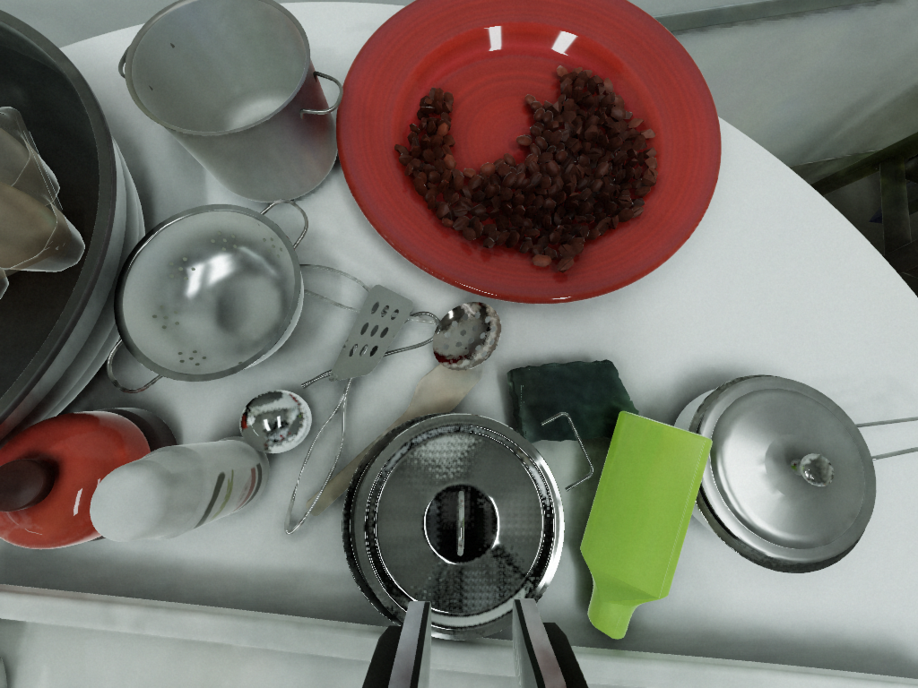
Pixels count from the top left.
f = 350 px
[request] Pick whichever of the grey metal container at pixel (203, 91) and the white shaker bottle at pixel (223, 474) is closer to the fingertips. Use a full sentence.
[reply] Among the grey metal container and the white shaker bottle at pixel (223, 474), the end effector's fingertips are closer to the white shaker bottle.
[request] Closer to the jaws, the surface at (17, 464) or is it the surface at (526, 403)? Use a full sentence.
[reply] When the surface at (17, 464) and the surface at (526, 403) are compared by distance to the fingertips, the closer is the surface at (526, 403).
[request] How far is the beans at pixel (515, 183) in front of your fingers, counting only the direction they point (cm)? No need to be exact. Use a full sentence.
[reply] The axial distance from the jaws to the beans at pixel (515, 183) is 11cm.
[request] Please tell me how far I should go up or down in the gripper frame to center on the beans at pixel (515, 183). (in cm) No need to be exact. Use a full sentence.
[reply] In the tool frame, the up-or-down offset from the tool line to the beans at pixel (515, 183) is 21cm up.
[request] Tell me the along-axis distance from the gripper's tips to the surface at (835, 589). (in cm) No need to be exact. Use a full sentence.
[reply] The approach-axis offset between the TCP and the surface at (835, 589) is 9cm.
